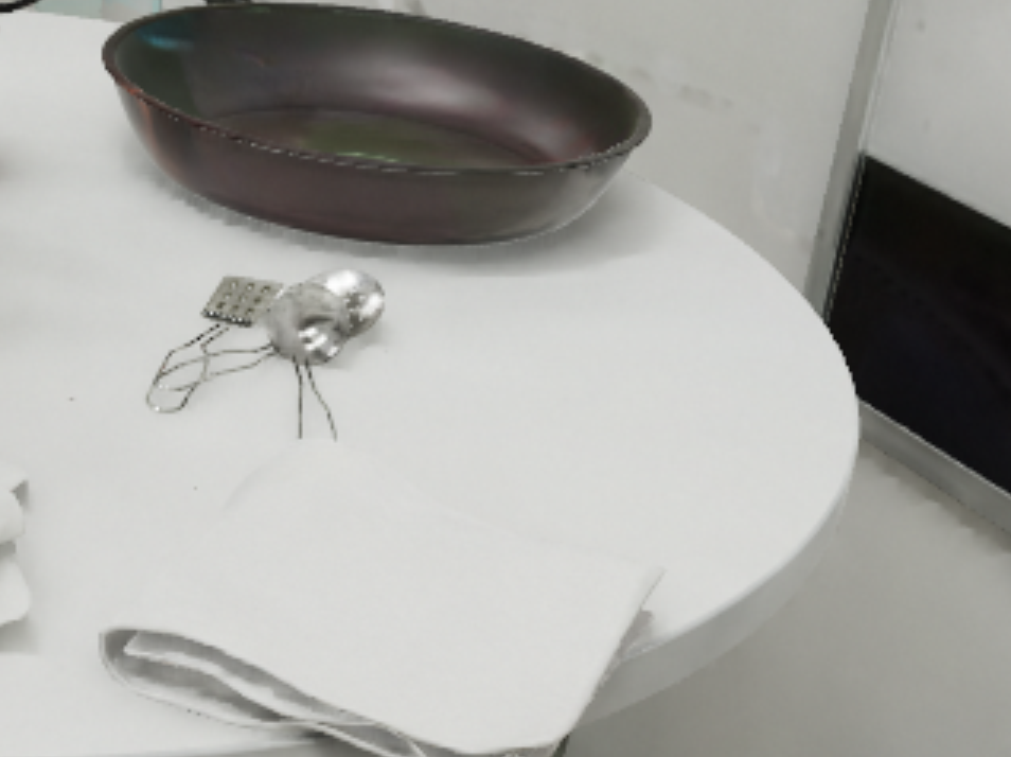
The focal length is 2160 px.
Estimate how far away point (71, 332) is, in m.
0.995
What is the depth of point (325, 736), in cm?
72.1
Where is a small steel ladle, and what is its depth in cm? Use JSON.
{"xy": [297, 332], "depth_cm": 100.2}
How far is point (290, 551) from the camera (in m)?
0.766
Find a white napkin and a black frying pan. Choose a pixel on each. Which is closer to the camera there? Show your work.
White napkin: at (341, 542), depth ≈ 78.0 cm
Black frying pan: at (335, 147), depth ≈ 128.6 cm
Depths: 78.0 < 128.6
Answer: white napkin
